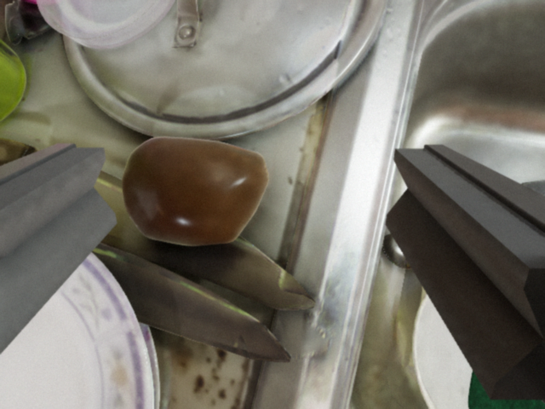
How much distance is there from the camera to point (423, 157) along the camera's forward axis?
0.088 metres

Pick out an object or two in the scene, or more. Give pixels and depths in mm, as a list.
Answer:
- kitchen knife (226,321): 202 mm

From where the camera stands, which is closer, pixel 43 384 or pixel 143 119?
pixel 43 384

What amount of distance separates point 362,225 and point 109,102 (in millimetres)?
188

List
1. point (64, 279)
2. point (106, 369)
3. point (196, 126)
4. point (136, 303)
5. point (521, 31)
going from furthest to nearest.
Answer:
point (521, 31) → point (196, 126) → point (136, 303) → point (106, 369) → point (64, 279)

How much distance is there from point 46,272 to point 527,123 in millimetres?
441

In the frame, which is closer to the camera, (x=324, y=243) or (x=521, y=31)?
(x=324, y=243)

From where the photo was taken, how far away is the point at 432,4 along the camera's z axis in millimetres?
258

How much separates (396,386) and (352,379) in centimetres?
16.1

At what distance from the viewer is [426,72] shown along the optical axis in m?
0.336

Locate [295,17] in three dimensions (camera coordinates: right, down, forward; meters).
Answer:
(0.015, -0.120, 0.247)

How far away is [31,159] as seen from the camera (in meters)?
0.083

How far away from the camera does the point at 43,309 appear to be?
0.212m

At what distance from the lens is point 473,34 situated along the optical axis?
1.018ft

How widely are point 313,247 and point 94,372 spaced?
13.5 centimetres

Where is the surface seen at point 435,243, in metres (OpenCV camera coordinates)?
(0.033, 0.008, 0.078)

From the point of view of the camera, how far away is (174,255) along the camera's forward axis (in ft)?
0.752

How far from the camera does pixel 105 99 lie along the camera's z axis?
0.264m
